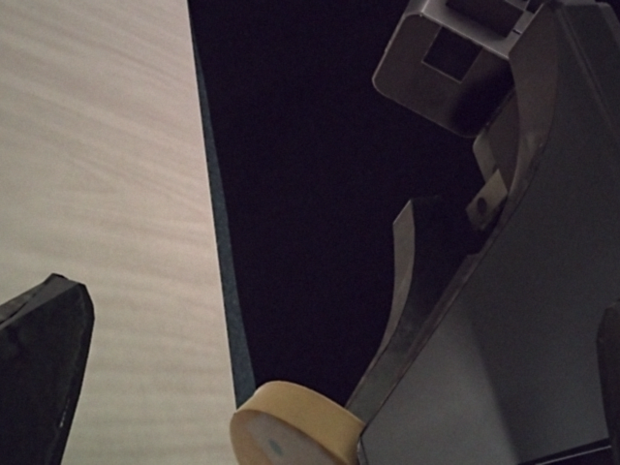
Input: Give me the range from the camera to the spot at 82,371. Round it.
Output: ~15 cm.
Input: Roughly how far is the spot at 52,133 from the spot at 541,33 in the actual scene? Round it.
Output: ~28 cm.
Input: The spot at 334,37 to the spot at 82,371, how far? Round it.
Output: ~108 cm.
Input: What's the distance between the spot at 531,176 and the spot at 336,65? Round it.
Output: ~98 cm.
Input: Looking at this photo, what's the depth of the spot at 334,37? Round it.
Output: ~119 cm.
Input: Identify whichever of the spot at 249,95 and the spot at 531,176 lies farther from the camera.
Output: The spot at 249,95.
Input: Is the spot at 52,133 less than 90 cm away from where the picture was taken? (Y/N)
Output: Y.
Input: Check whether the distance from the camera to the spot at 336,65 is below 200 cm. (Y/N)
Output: Y.
